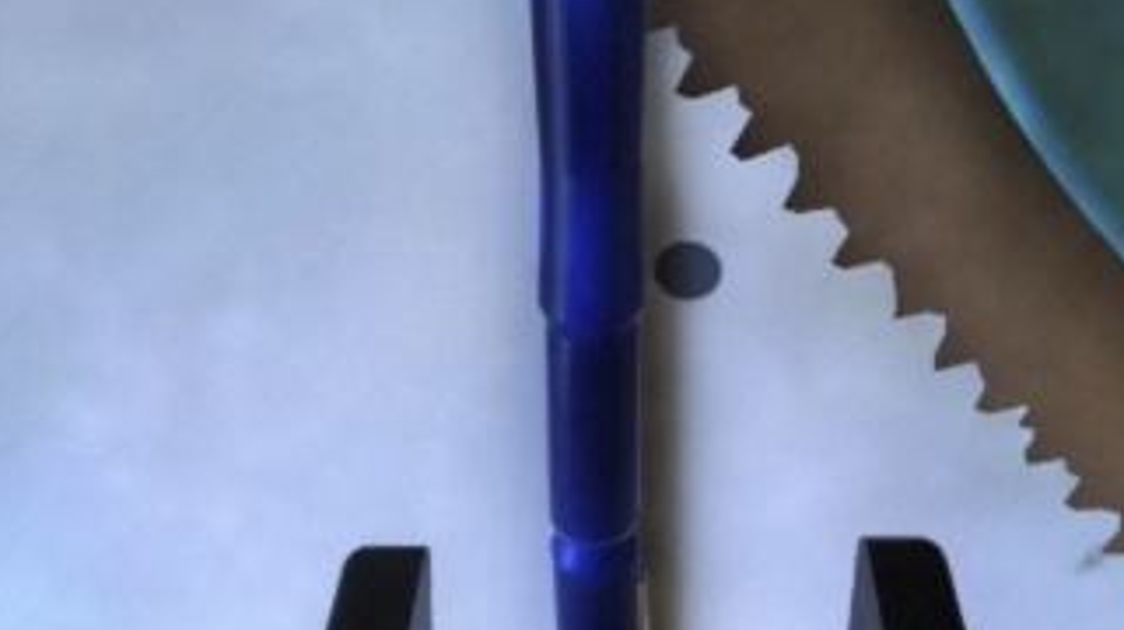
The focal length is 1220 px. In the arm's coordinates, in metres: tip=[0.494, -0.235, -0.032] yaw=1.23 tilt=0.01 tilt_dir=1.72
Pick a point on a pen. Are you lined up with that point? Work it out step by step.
Pen: pixel (600, 582)
Going straight down, the gripper lands at: (624, 409)
Offset right in the image ~ -0.003 m
Offset up in the image ~ -0.022 m
Image right, in the arm's axes = (cos(yaw), sin(yaw)) = (cos(1.23), sin(1.23)) = (0.334, 0.942)
Image up, in the arm's axes = (-sin(yaw), cos(yaw)) = (-0.942, 0.334)
Move = offset right * image right + offset up * image up = -0.003 * (0.334, 0.942) + (-0.022) * (-0.942, 0.334) = (0.020, -0.010) m
Target = tip + move = (0.494, -0.235) + (0.020, -0.010) = (0.514, -0.245) m
Length of the move = sqrt(0.020**2 + (-0.010)**2) = 0.022 m
Lined up (within 0.02 m)? 0.022 >= 0.02, so no
